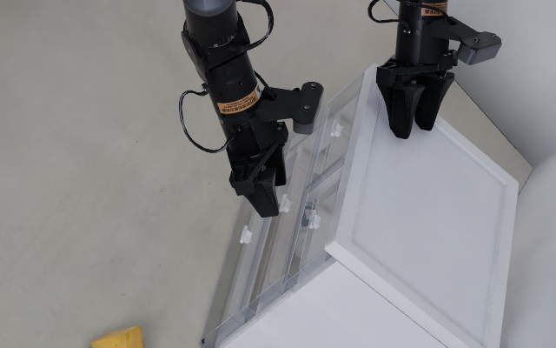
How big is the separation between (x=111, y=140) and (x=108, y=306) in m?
0.254

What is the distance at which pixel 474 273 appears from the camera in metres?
2.403

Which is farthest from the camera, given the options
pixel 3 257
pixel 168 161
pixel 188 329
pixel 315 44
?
pixel 315 44

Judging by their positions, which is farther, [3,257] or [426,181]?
[426,181]

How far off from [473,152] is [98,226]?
0.489 m

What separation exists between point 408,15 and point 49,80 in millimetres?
432

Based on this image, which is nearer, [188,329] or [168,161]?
[188,329]

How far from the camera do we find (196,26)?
2253 mm

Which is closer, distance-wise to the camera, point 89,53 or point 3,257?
point 3,257

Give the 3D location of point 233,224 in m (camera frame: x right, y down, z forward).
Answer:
(-0.055, 0.061, 2.543)

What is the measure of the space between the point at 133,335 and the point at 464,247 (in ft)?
1.403

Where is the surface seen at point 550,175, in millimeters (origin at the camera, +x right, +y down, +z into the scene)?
(396, 2, 3002)

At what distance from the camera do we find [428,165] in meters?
2.467

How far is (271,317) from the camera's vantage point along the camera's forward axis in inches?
91.36

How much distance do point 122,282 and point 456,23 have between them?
0.498 meters

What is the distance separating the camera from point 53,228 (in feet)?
7.585

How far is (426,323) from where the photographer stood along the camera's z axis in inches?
90.16

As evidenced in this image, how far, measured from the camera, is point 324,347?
7.662 feet

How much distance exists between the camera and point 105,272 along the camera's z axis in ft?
7.644

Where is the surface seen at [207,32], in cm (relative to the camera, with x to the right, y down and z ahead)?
(-7.7, -15.4, 225.7)

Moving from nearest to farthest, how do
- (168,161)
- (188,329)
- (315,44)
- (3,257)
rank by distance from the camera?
(3,257), (188,329), (168,161), (315,44)

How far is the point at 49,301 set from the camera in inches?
88.24

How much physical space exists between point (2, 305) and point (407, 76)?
22.15 inches
